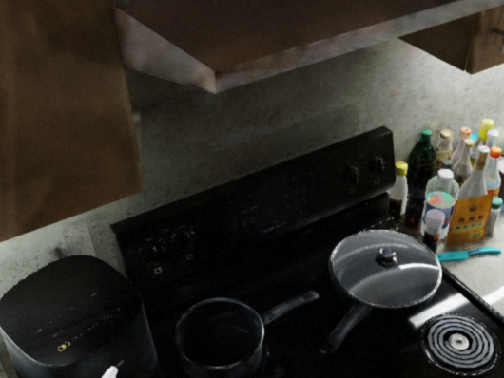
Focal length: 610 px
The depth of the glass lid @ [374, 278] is 1.43 metres.
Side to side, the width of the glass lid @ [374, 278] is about 0.27 metres.
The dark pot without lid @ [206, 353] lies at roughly 1.37 metres from the camera.
